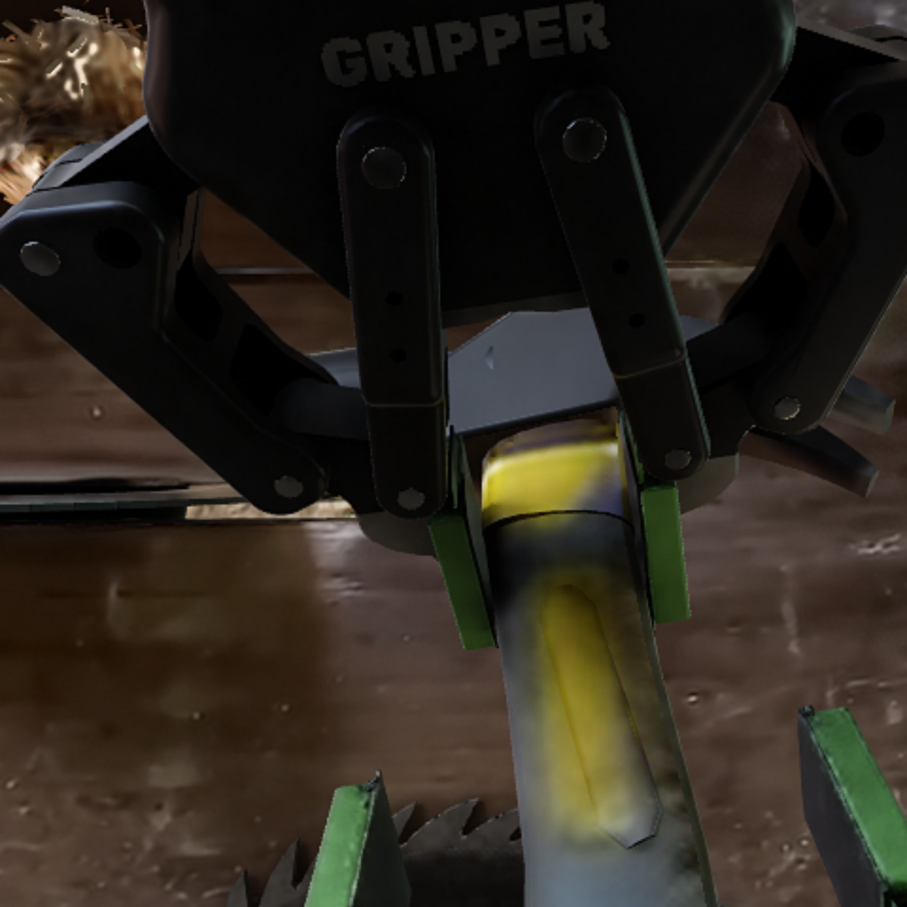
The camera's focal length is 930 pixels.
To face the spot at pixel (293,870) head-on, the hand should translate 3.8 inches to the left and 5.8 inches down.
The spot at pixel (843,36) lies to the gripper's right.
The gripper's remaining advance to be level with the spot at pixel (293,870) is 5.4 inches.
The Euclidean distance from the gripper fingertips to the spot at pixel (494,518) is 2.1 inches.
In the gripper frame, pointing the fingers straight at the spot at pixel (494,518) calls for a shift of 0.7 inches to the left and 1.2 inches up.
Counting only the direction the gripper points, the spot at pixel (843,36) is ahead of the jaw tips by 0.2 inches.
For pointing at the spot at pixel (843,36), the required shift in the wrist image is up.
